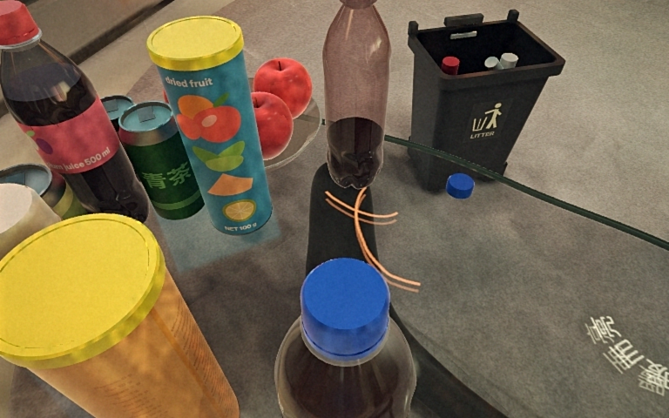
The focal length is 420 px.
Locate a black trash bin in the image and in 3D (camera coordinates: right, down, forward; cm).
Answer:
(486, 116), at (31.1, -19.0, 86.7)

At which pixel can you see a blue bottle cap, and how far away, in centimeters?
(462,189), 46.9 centimeters

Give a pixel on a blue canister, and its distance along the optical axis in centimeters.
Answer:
[223,135], 35.2 centimeters

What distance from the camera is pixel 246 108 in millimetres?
354

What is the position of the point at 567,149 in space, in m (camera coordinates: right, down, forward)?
(0.615, -0.158, 1.121)

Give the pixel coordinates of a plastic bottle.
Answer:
[345,49]

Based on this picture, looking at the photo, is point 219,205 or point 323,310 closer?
point 323,310

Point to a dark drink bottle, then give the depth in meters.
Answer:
(360, 352), 0.142 meters

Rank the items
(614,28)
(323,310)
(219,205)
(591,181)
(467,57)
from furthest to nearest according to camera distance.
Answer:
(614,28) > (591,181) > (467,57) > (219,205) > (323,310)

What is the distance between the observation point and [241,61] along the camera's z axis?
1.086 feet

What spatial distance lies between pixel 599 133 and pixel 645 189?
21.9 centimetres

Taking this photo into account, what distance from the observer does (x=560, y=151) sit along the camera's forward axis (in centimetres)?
111.5

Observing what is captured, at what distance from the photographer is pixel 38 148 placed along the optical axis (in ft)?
1.151

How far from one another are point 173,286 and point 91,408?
68 millimetres

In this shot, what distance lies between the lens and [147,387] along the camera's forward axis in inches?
7.82

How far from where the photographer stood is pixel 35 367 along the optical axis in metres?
0.158

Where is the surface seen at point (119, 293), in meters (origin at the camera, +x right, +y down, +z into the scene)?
(-0.086, 0.034, 0.171)

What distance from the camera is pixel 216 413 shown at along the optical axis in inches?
10.70

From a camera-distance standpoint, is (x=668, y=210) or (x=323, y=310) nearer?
(x=323, y=310)

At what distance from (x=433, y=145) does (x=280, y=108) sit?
0.523 m

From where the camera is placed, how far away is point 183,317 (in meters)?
0.212

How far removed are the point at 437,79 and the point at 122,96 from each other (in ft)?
1.772
